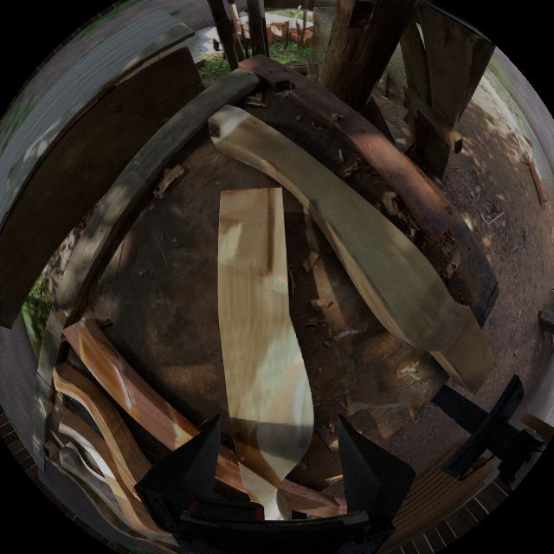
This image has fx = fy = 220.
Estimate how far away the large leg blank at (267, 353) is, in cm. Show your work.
Physical span ≈ 5.4 cm
Edges: (223, 359), (300, 349)
Span in the image = √((300 - 223)² + (359 - 349)²) = 78 px
Distance = focal length · physical span / span in the image = 220 · 5.4 / 78 = 15.2 cm
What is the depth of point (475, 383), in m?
0.165
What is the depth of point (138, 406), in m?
0.192
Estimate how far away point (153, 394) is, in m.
0.205
